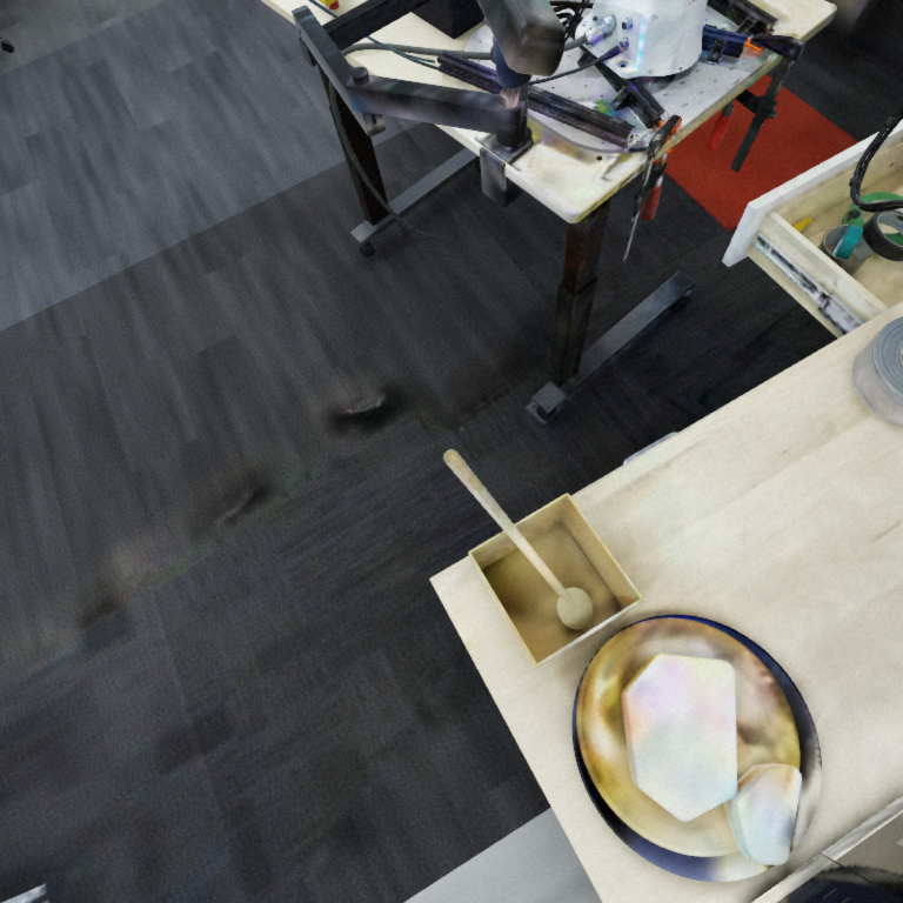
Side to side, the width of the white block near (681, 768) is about 0.105 m.
